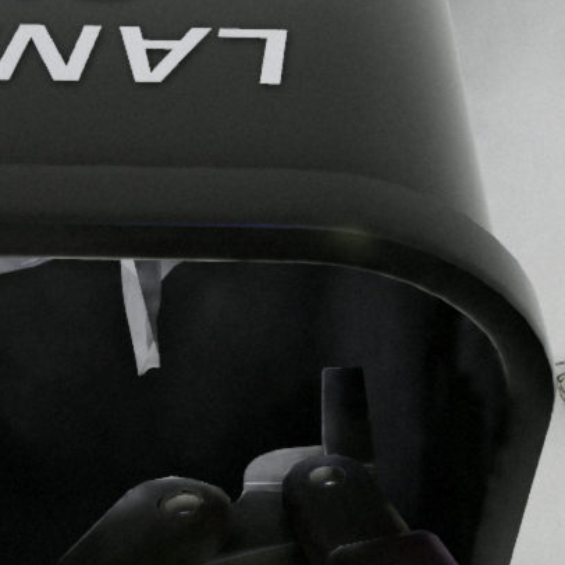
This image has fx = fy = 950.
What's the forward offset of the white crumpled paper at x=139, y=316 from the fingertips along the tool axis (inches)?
About 2.6 inches.

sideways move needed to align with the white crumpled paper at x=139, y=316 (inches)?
2.8 inches left.

